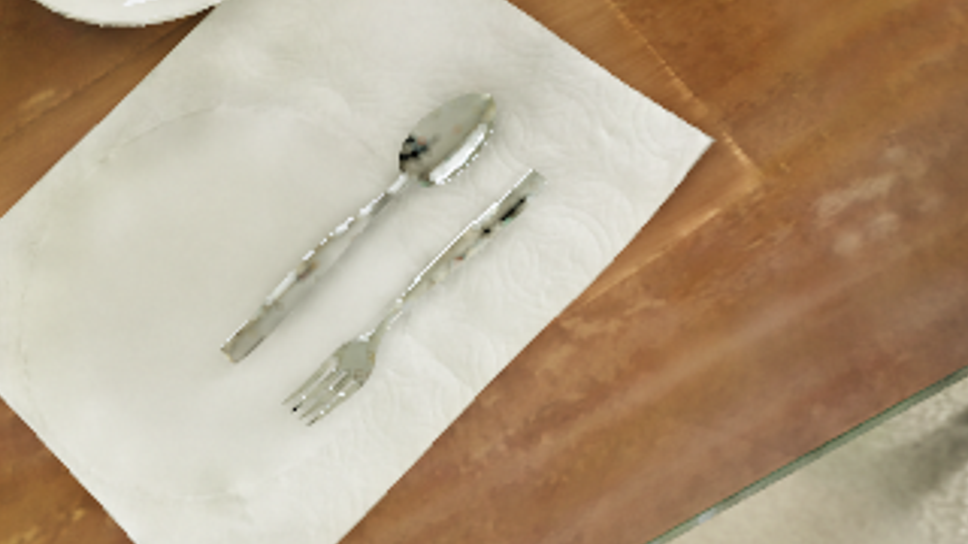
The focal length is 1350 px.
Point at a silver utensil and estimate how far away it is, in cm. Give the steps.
Position in the image: (437, 158)
Opposite edges: (227, 359), (489, 96)
Span in pixels = sqrt((489 - 227)^2 + (359 - 96)^2) = 371 px
Physical span: about 19.9 cm
Distance from the camera = focal length * physical span / span in pixels = 1350 * 19.9 / 371 = 72.4 cm
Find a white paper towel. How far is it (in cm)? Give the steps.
Position in the image: (222, 216)
Opposite edges: (72, 474), (529, 18)
Span in pixels = sqrt((529 - 72)^2 + (474 - 18)^2) = 646 px
Physical span: about 35.2 cm
Distance from the camera = focal length * physical span / span in pixels = 1350 * 35.2 / 646 = 73.6 cm
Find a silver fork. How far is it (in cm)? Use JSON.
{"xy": [361, 355], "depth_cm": 69.7}
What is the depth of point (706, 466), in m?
0.64
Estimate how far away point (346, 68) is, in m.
0.76
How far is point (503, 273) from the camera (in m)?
0.70
